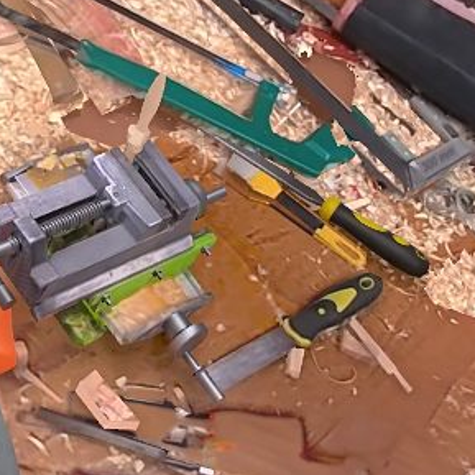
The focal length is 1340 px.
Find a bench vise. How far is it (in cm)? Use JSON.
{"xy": [127, 219], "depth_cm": 102.3}
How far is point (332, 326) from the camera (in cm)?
114.5
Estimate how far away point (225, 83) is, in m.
1.29
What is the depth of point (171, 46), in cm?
128.7
